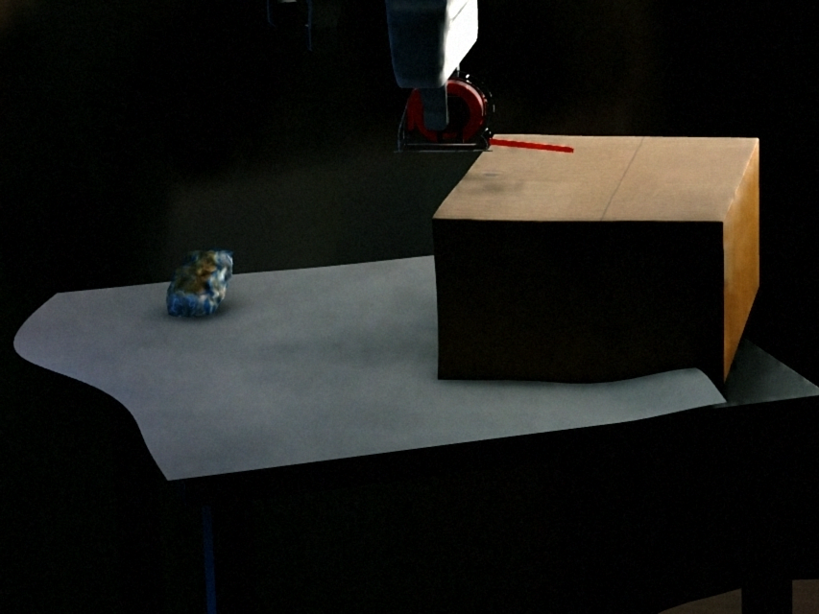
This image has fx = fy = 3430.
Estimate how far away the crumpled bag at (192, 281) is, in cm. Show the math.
True span ~ 4.6 cm
Endpoints: (171, 281), (228, 283)
Span in the image = sqrt((228 - 171)**2 + (283 - 281)**2) = 57 px
Depth = focal length * true span / span in the image = 3430 * 4.6 / 57 = 276.8 cm
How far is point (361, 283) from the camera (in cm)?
285.9
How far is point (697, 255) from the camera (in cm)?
251.8
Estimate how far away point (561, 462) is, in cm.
298.8
